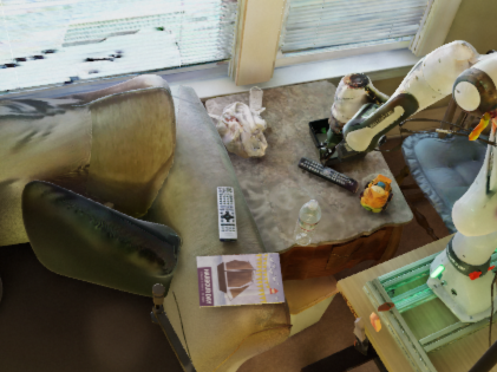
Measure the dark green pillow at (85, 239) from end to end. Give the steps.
Real span ~ 43.6 cm
Opposite edges: (22, 216), (173, 272)
Span in pixels = sqrt((173 - 22)**2 + (272 - 216)**2) = 161 px
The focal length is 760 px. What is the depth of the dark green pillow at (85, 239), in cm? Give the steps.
Depth = focal length * real span / span in pixels = 760 * 43.6 / 161 = 205.8 cm
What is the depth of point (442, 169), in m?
2.799
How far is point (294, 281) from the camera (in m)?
2.656
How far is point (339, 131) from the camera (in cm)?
212.0
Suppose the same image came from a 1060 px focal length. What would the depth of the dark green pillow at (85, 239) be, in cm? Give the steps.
Depth = focal length * real span / span in pixels = 1060 * 43.6 / 161 = 287.1 cm
